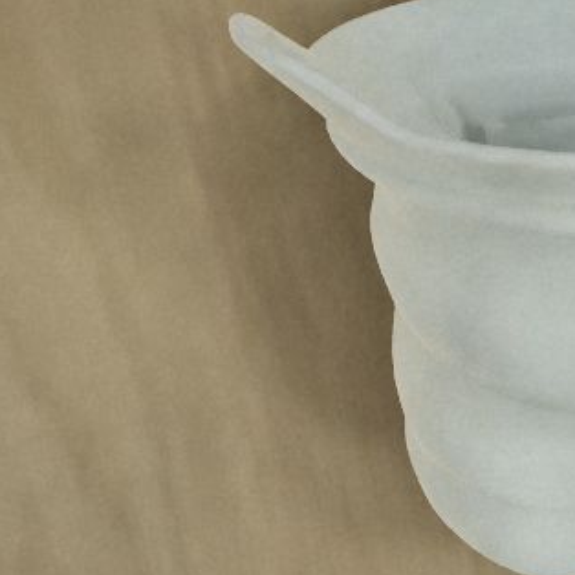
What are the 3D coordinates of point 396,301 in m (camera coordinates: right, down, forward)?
(0.014, 0.002, 0.150)

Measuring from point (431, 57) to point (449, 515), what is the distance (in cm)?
6.6

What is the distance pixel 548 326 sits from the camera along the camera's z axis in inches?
5.18

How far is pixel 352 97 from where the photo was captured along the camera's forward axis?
0.403 feet

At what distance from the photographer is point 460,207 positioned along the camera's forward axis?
0.414 ft

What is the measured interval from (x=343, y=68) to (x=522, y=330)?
1.82 inches

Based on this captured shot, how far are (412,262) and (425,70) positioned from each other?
4.0 cm

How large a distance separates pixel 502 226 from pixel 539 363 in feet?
0.06

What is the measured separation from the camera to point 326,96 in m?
0.12

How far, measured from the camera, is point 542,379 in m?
0.13

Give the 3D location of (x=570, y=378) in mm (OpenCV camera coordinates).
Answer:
(32, 10, 132)

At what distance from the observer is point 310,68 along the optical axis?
0.12 metres

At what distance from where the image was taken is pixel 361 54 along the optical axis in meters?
0.16

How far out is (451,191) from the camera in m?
0.13

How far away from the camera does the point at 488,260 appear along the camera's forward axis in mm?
134

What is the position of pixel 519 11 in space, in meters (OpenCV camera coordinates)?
(0.035, -0.042, 0.177)
